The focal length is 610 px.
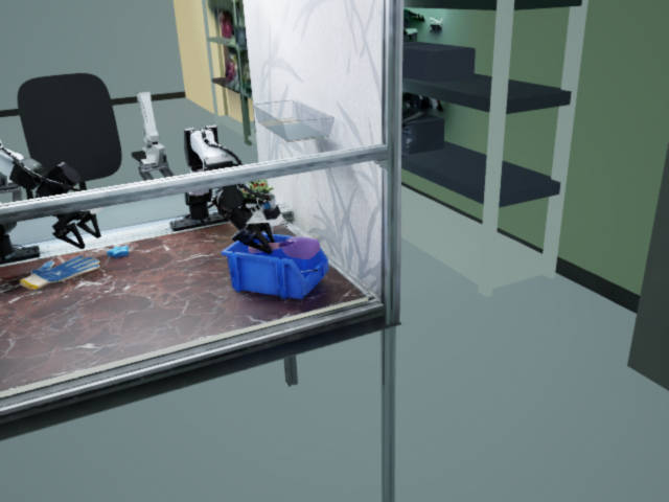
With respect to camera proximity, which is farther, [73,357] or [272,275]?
[272,275]

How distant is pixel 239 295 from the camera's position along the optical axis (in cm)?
160.4

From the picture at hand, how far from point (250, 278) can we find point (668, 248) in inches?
60.40

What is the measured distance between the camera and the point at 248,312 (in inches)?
59.79

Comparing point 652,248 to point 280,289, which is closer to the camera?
point 280,289

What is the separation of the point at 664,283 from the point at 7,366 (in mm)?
2120

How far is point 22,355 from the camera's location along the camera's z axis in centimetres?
137.4

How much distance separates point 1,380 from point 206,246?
0.753 metres

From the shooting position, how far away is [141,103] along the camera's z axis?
256.2cm

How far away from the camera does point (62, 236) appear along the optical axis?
1.745 meters

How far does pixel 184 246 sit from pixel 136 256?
0.148 metres

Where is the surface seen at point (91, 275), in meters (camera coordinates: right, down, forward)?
(-0.692, 0.070, 1.746)

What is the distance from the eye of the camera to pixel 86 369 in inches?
51.52

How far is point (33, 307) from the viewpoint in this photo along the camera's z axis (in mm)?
1578

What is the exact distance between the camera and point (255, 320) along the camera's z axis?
58.20 inches

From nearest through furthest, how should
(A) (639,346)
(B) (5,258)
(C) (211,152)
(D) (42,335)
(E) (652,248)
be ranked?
(D) (42,335) → (C) (211,152) → (B) (5,258) → (E) (652,248) → (A) (639,346)

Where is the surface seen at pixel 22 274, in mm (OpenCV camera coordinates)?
(-901, 68, 1769)
